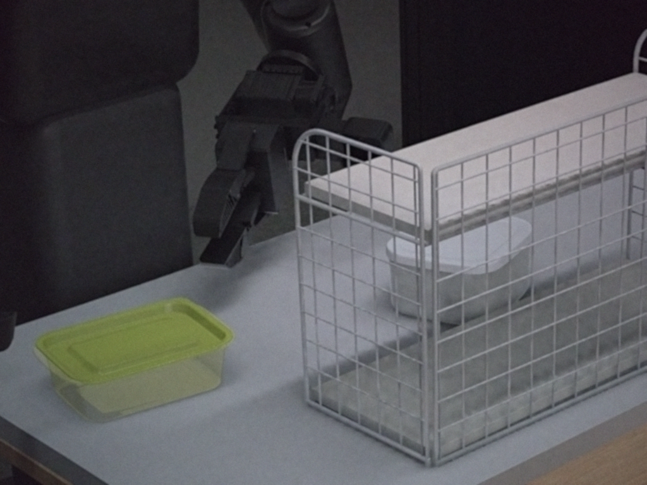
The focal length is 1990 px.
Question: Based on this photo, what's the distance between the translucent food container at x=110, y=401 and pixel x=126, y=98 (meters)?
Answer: 0.36 metres.

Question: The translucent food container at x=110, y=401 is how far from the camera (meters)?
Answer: 1.64 metres.

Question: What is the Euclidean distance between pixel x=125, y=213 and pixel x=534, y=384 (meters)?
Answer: 0.47 metres.

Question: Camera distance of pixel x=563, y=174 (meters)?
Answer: 1.55 metres.

